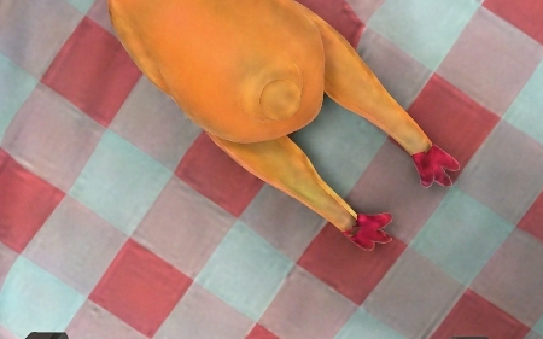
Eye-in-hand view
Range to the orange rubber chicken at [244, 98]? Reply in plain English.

From the lens, the orange rubber chicken at [244, 98] is about 28.2cm away.

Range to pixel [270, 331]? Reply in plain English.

From the lens, pixel [270, 331] is about 36.3cm away.

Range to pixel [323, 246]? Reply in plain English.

From the lens, pixel [323, 246] is about 35.5cm away.

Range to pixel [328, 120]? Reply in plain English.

From the lens, pixel [328, 120] is about 34.4cm away.

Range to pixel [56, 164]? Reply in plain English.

From the lens, pixel [56, 164] is about 34.8cm away.

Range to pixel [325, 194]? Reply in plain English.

From the lens, pixel [325, 194] is about 32.5cm away.

